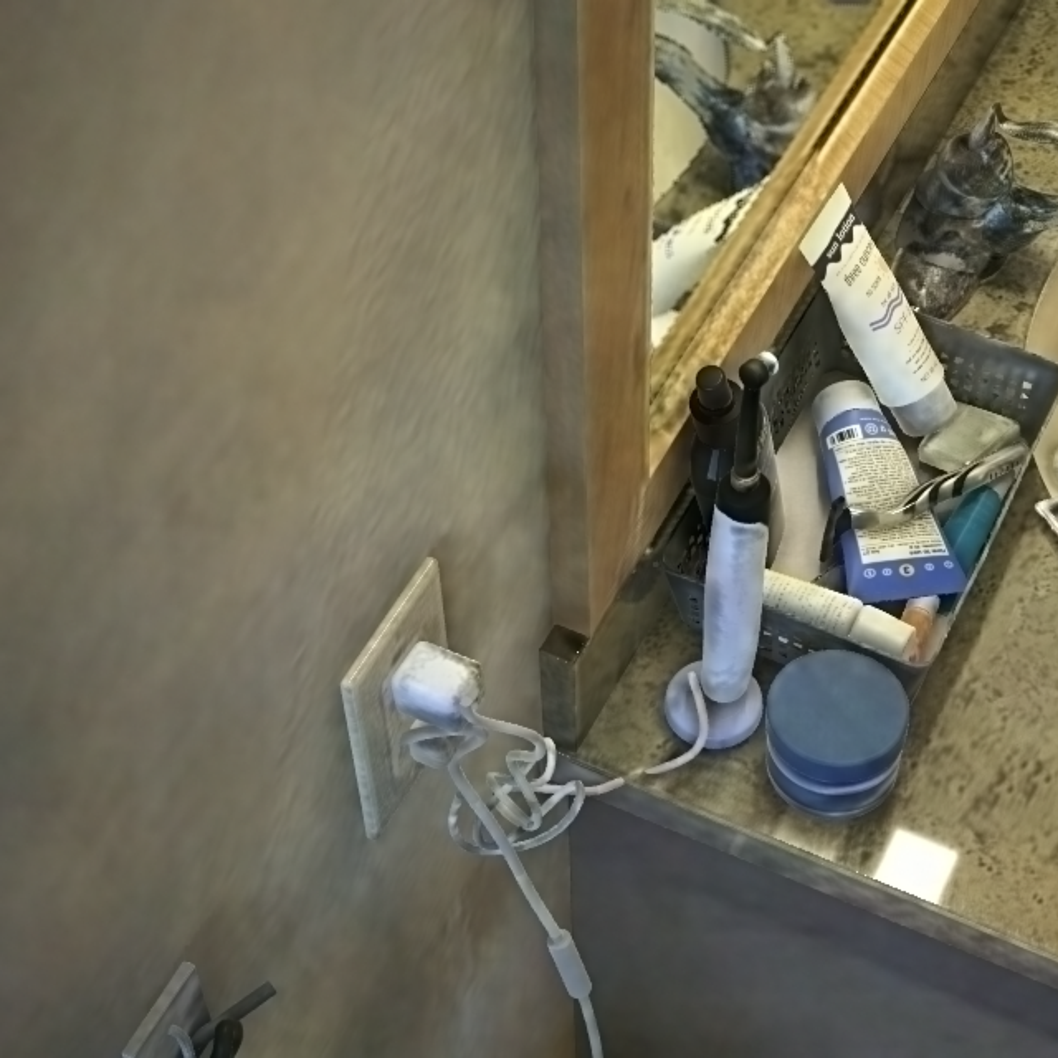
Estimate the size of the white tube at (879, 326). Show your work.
Actual size ~ 14.3 cm
Endpoints: (819, 214), (936, 431)
Apparent size = sqrt((936 - 819)**2 + (431 - 214)**2) = 247 px
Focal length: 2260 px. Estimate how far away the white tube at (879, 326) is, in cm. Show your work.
Depth = focal length * actual size / apparent size = 2260 * 14.3 / 247 = 130.8 cm
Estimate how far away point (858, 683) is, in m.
1.131
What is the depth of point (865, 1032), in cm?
131.6
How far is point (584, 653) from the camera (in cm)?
110.7
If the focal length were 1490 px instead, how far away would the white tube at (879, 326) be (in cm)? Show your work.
Depth = focal length * actual size / apparent size = 1490 * 14.3 / 247 = 86.3 cm
